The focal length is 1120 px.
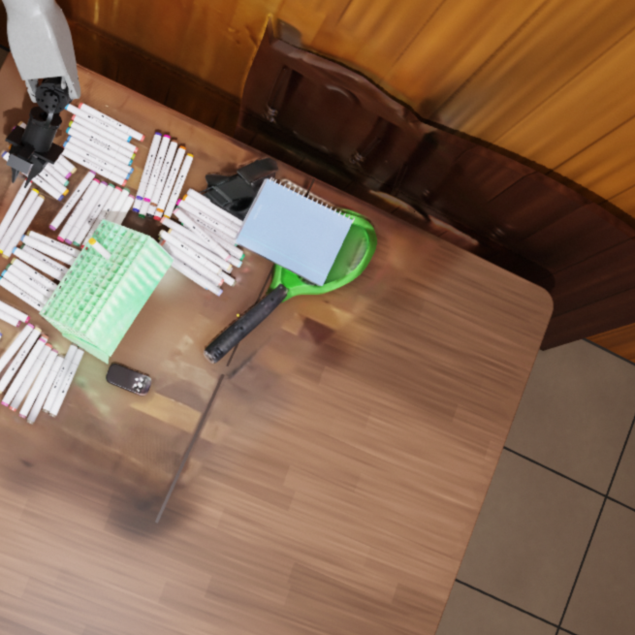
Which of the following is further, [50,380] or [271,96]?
[271,96]

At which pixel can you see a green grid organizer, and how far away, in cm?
(134,269), 218.2 cm

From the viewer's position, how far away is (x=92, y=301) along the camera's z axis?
2.17 metres

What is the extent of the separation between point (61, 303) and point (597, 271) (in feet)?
4.04

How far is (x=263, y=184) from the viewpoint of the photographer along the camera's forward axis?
240.1 centimetres

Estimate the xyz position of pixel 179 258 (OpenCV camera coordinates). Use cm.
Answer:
(-28.5, -12.3, 232.3)

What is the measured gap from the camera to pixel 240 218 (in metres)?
2.39

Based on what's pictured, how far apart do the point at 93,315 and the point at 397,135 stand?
0.79m

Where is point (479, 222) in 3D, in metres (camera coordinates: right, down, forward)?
(0.385, -0.226, 2.678)

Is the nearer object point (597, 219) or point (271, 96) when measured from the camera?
point (597, 219)

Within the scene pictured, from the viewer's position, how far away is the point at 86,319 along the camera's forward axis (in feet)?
7.04

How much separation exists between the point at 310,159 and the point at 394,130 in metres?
0.40

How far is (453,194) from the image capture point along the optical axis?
261.0 cm

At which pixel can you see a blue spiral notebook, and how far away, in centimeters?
[289, 215], 239.7 centimeters

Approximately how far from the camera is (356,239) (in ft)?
8.02

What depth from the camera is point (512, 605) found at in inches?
124.41

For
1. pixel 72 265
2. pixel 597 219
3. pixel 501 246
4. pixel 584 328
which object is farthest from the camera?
pixel 584 328

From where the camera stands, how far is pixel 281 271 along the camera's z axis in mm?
2395

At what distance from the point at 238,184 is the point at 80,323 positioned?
1.543 ft
